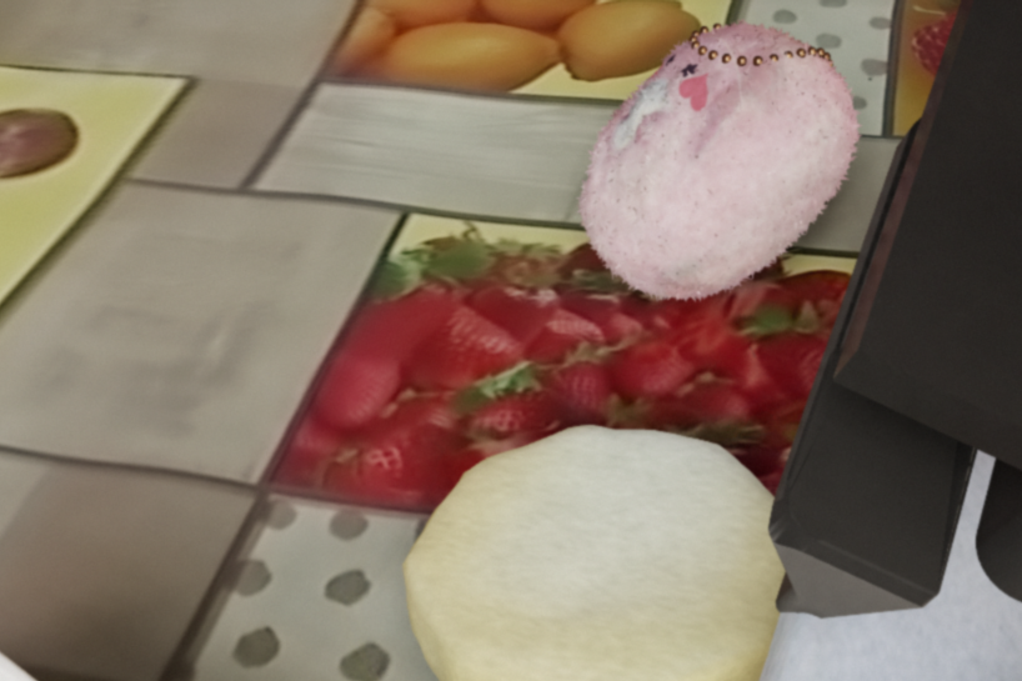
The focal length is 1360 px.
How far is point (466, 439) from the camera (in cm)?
29.4
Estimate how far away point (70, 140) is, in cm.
38.6
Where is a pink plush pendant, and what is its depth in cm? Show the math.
Location: (707, 199)
Opposite edges: (612, 275), (823, 50)
Apparent span = √((823 − 612)² + (275 − 50)²) = 308 px
Real span ≈ 7.0 cm
Depth = focal length × real span / apparent span = 1360 × 7.0 / 308 = 30.9 cm
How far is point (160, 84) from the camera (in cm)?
40.6
